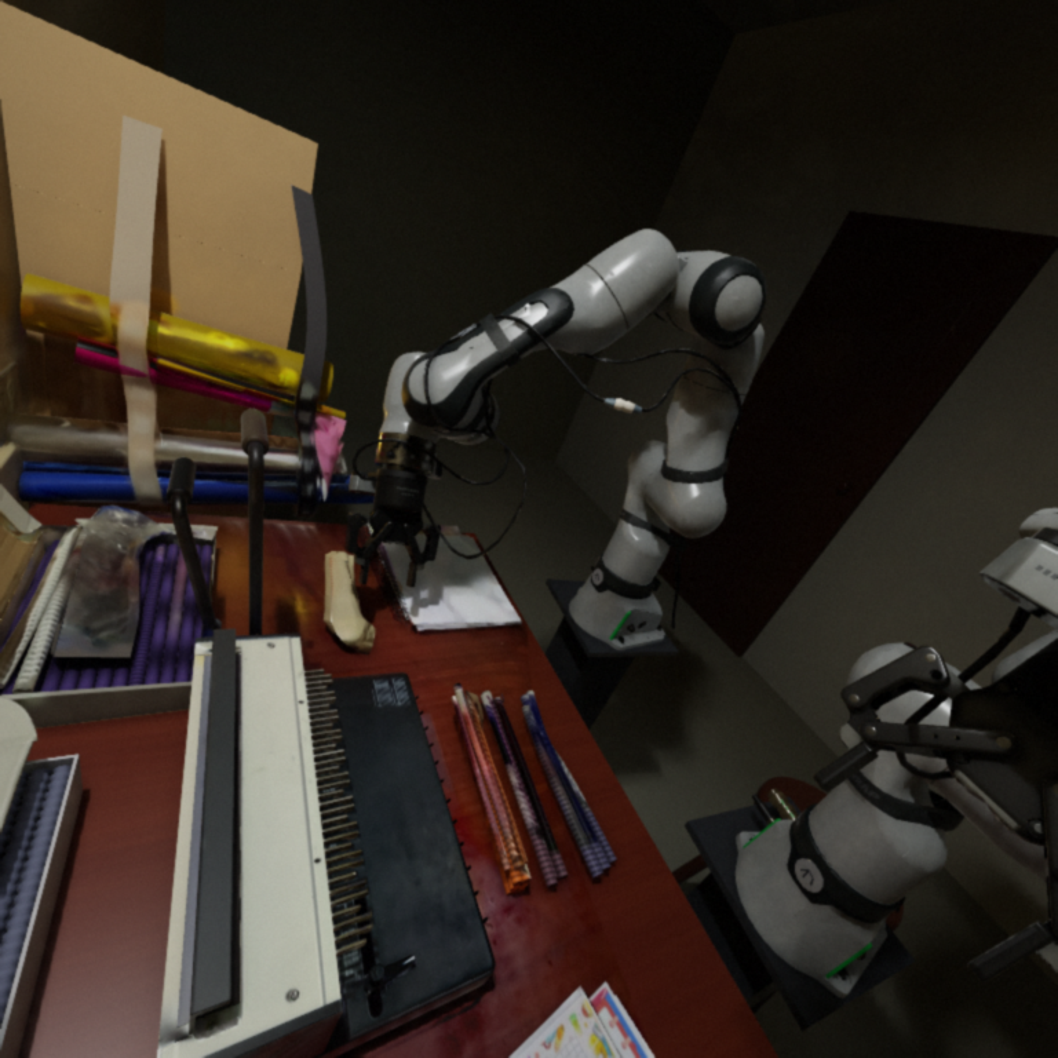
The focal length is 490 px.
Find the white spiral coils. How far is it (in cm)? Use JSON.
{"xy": [51, 613], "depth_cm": 57.4}
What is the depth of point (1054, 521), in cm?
25.0
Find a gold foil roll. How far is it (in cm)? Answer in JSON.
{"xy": [273, 383], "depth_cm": 95.5}
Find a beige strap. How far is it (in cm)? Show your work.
Location: (130, 298)
Endpoints: (134, 118), (139, 506)
Apparent size = √((139 − 134)² + (506 − 118)²) = 388 px
Physical size ≈ 61.1 cm
Depth = focal length × physical size / apparent size = 490 × 61.1 / 388 = 77.2 cm
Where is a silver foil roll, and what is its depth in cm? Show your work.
Location: (68, 449)
Endpoints: (66, 464), (69, 417)
Apparent size = √((69 − 66)² + (464 − 417)²) = 47 px
Physical size ≈ 8.0 cm
Depth = focal length × physical size / apparent size = 490 × 8.0 / 47 = 83.4 cm
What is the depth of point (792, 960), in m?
0.593
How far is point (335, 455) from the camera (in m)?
1.035
